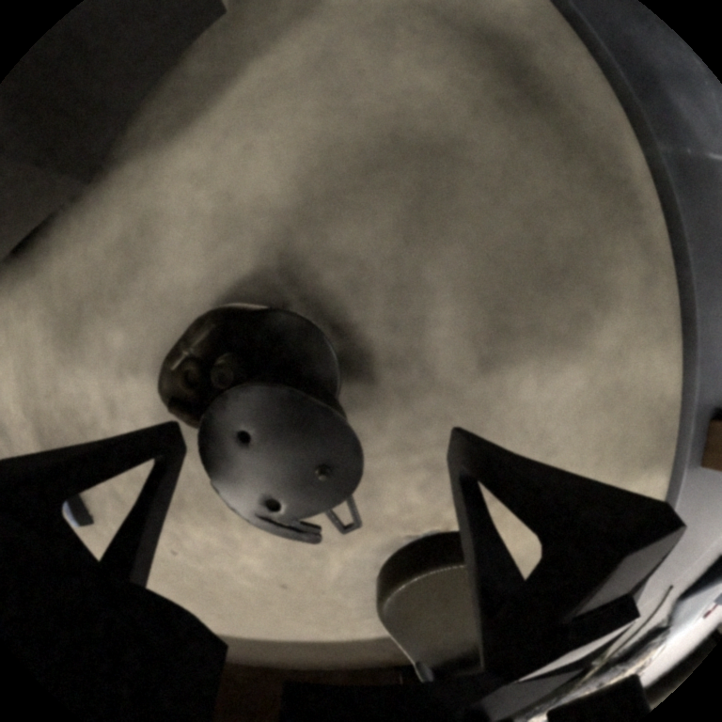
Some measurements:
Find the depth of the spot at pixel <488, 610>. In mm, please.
Roughly 60 millimetres from the viewpoint.
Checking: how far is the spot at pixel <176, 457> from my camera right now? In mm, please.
It's about 98 millimetres away.
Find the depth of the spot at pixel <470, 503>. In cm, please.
About 8.5 centimetres.
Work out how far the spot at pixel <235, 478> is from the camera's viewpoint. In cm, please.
Around 9.1 centimetres.
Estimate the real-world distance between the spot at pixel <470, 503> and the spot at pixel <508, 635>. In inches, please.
Close to 1.7 inches.
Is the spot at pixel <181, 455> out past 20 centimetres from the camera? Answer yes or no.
No
